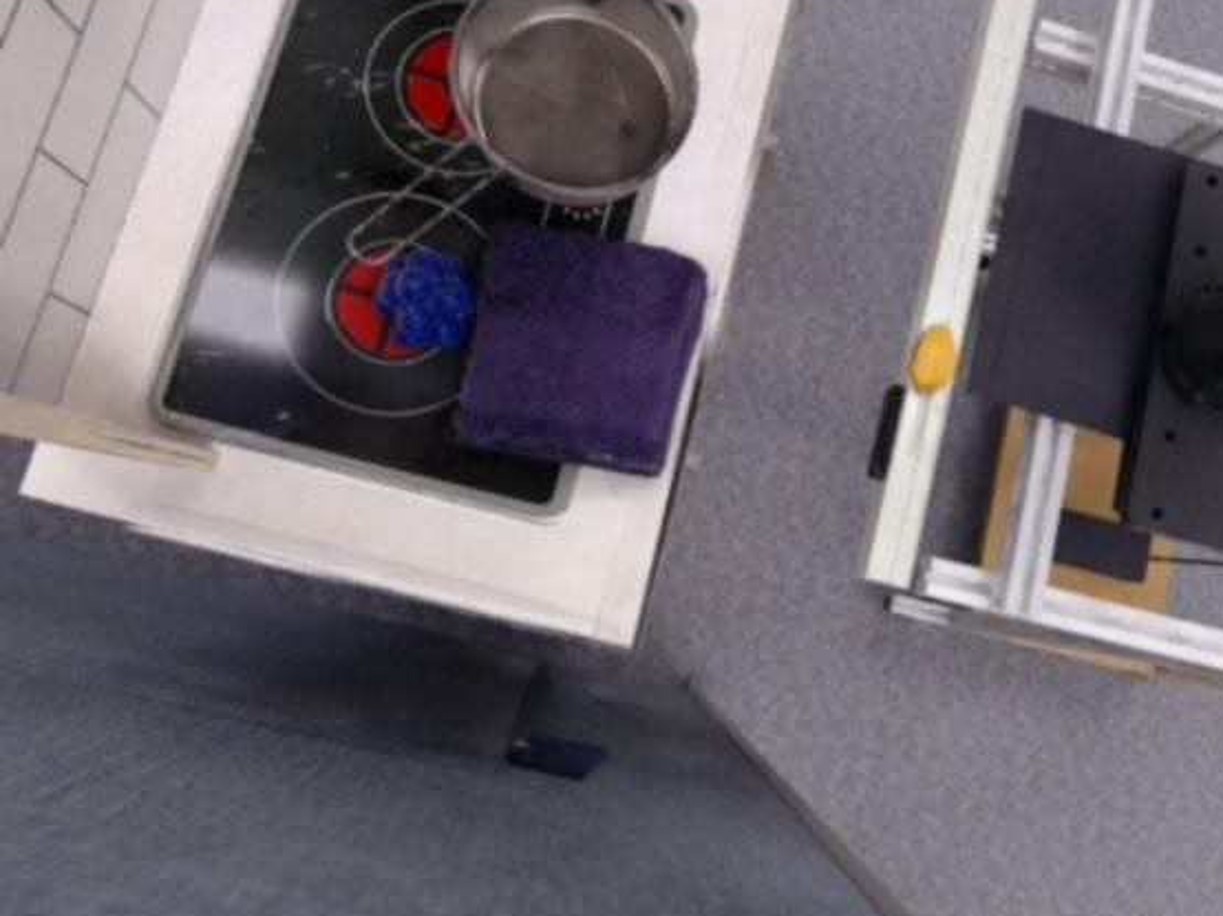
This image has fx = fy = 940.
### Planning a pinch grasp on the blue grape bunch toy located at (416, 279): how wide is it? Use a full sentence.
The breadth of the blue grape bunch toy located at (416, 279) is about 4.5 cm.

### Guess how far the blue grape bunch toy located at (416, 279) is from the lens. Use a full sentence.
The blue grape bunch toy located at (416, 279) is at a depth of 41.4 cm.

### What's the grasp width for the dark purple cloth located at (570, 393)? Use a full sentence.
The estimated width of the dark purple cloth located at (570, 393) is 10.2 cm.

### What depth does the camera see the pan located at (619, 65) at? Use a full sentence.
In camera coordinates, the pan located at (619, 65) has a depth of 41.0 cm.

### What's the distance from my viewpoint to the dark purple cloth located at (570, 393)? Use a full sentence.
In this image, the depth of the dark purple cloth located at (570, 393) is roughly 43.8 cm.

